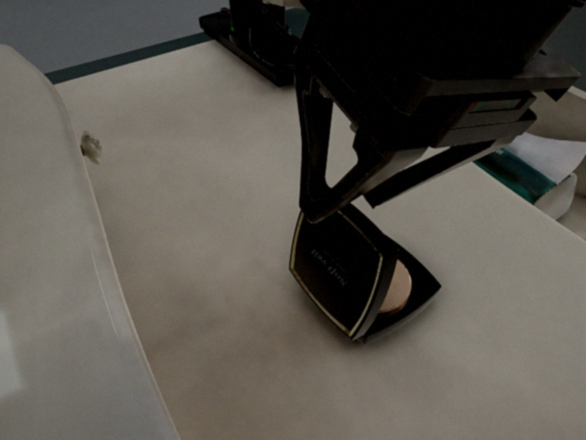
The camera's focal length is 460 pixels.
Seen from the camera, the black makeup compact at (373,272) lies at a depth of 22.3 cm.
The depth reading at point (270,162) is 39.3 cm.
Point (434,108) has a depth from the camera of 15.3 cm.
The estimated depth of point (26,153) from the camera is 24.6 cm.
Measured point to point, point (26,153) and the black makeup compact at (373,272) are 19.2 cm apart.
